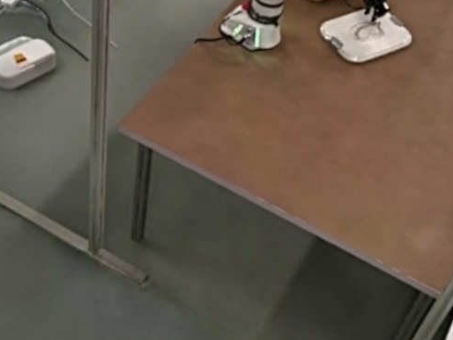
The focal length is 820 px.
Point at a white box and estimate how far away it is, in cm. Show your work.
Position in the image: (17, 69)
Edge pixels: (15, 48), (31, 79)
Span in pixels = sqrt((31 - 15)^2 + (79 - 48)^2) = 35 px
True span ≈ 16.2 cm
Distance from the camera = focal length * true span / span in pixels = 820 * 16.2 / 35 = 379.5 cm
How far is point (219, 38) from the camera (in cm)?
295.8
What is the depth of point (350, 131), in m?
2.786
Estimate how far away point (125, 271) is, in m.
3.064
